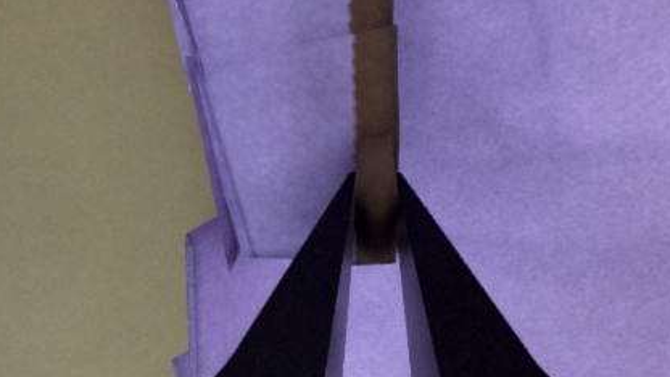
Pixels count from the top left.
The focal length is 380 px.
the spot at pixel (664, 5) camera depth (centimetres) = 15
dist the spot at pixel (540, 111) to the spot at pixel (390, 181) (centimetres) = 12
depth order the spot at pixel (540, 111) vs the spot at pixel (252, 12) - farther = spot at pixel (540, 111)
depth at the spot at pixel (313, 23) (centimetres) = 12
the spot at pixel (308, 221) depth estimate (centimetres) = 15
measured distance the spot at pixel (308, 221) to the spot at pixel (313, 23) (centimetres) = 7
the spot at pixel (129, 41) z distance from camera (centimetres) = 23
